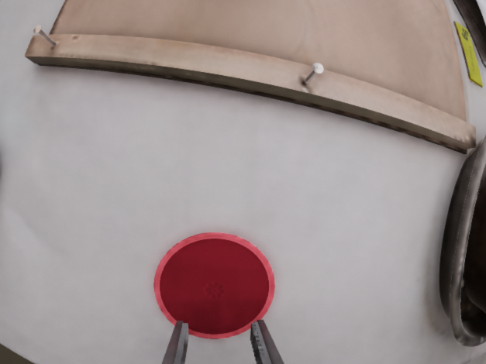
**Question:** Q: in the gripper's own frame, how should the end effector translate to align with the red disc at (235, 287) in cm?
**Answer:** right 1.3, up 0.6

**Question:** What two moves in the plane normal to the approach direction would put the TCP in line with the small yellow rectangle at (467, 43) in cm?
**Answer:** right 33.0, up 25.0

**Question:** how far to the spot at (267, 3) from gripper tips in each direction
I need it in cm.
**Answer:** right 4.4, up 24.1, forward 5.1

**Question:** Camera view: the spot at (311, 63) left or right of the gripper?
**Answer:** right

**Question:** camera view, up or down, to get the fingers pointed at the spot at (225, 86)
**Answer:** up

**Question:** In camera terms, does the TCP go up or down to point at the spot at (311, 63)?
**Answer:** up

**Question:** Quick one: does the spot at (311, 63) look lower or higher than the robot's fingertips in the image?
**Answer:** higher

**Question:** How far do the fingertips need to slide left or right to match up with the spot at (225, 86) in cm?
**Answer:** right 0.5

